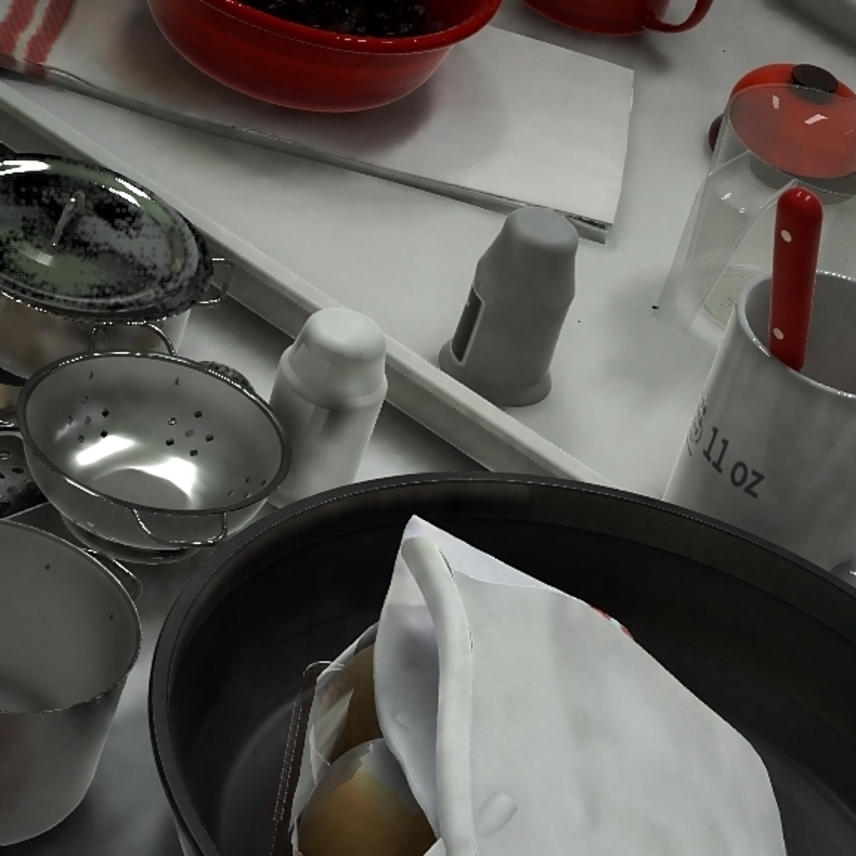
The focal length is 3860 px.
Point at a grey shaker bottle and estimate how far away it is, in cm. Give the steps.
Location: (522, 329)
Edge pixels: (463, 310), (557, 343)
Apparent span = sqrt((557 - 463)**2 + (343 - 310)**2) = 100 px
True span ~ 3.8 cm
Depth = focal length * true span / apparent span = 3860 * 3.8 / 100 = 146.7 cm
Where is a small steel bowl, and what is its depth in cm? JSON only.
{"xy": [162, 489], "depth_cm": 137.1}
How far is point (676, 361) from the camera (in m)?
1.542
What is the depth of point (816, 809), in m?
1.338
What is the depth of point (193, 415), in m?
1.389
